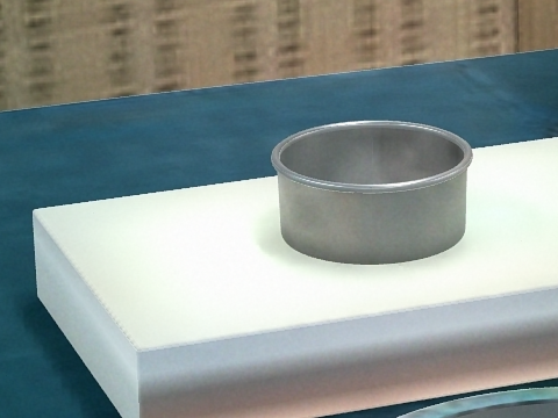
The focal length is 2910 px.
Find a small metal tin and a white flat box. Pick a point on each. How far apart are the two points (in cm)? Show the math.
Small metal tin: at (322, 168), depth ≈ 75.1 cm
White flat box: at (128, 266), depth ≈ 71.7 cm
Difference across the image ≈ 5.3 cm
Depth difference = 75.1 − 71.7 = 3.4 cm
Straight-line distance = √(difference across the image² + depth difference²) = √(5.3² + 3.4²) = 6.3 cm
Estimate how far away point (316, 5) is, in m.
1.45
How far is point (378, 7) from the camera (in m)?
1.45
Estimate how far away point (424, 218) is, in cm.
71.4
